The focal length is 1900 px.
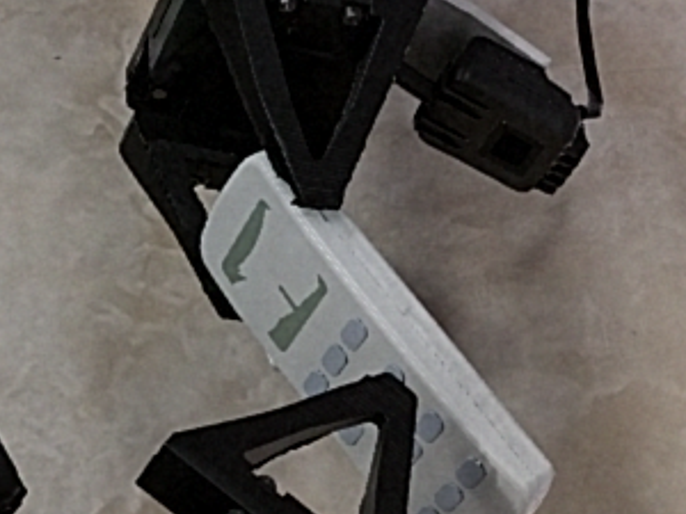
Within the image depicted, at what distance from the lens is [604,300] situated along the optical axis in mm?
714

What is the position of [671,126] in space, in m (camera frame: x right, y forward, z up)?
(0.132, 0.770, 0.052)

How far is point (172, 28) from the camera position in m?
0.584

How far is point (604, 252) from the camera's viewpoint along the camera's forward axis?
2.391 feet

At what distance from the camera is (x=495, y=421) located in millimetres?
523

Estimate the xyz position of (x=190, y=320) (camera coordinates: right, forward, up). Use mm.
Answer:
(-57, 708, -24)

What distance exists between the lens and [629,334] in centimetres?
70.4

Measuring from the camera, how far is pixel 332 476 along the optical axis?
2.183 ft

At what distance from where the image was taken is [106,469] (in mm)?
667

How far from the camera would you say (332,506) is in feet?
2.158
